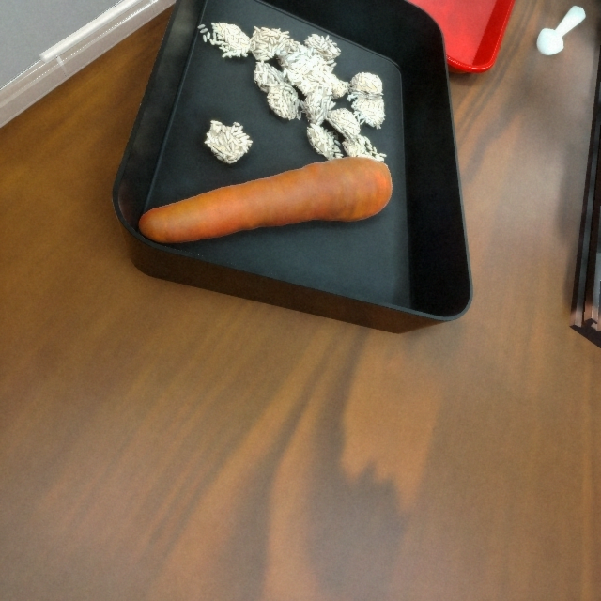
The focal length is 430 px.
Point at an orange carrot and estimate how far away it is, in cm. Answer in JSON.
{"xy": [361, 196], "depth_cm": 24.7}
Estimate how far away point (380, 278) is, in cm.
26.9
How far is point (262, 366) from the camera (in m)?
0.221
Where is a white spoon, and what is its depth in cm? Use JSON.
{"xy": [548, 40], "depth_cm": 49.0}
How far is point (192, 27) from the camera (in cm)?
28.1
